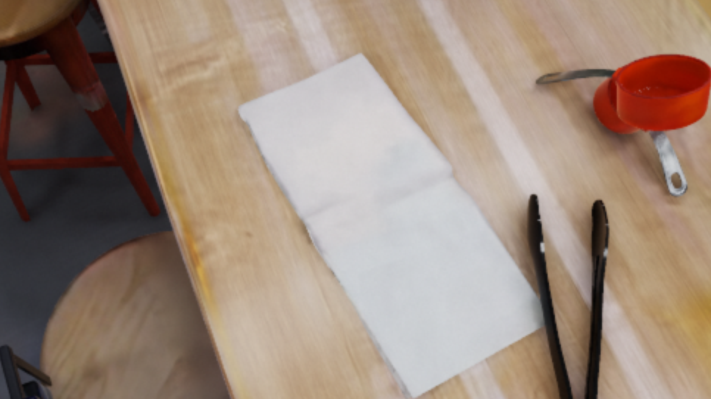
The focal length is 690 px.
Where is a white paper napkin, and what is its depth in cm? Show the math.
Location: (384, 183)
Opposite edges: (309, 76), (479, 361)
Size in pixels = √((479 - 309)² + (361 - 76)²) = 332 px
True size ≈ 30.9 cm
Distance = focal length × true size / size in pixels = 690 × 30.9 / 332 = 64.2 cm
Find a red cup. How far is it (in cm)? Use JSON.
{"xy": [649, 80], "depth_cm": 63.7}
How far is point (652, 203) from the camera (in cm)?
63.6
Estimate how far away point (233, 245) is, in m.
0.606
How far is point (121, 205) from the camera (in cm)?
166.8
